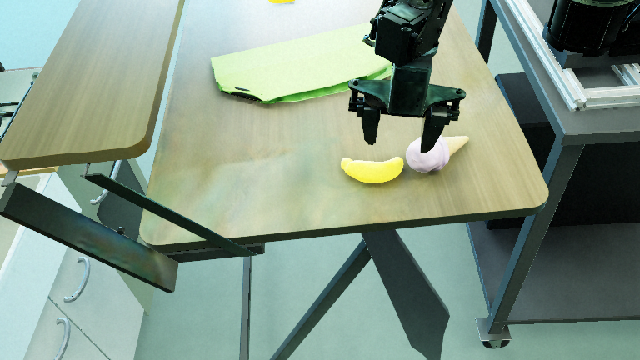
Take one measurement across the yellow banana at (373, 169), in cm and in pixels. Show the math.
Actual size ≈ 6.3 cm
Edge pixels: (344, 170), (402, 169)
Size in pixels = √((402 - 344)² + (170 - 169)²) = 58 px
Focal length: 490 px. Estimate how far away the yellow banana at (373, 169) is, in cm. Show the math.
Distance from the camera = focal length · actual size / size in pixels = 490 · 6.3 / 58 = 53.2 cm
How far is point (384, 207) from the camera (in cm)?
50.3
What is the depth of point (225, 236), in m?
0.494
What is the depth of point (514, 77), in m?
1.017
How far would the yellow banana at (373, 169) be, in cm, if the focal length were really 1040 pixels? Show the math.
Distance from the camera = focal length · actual size / size in pixels = 1040 · 6.3 / 58 = 113.0 cm
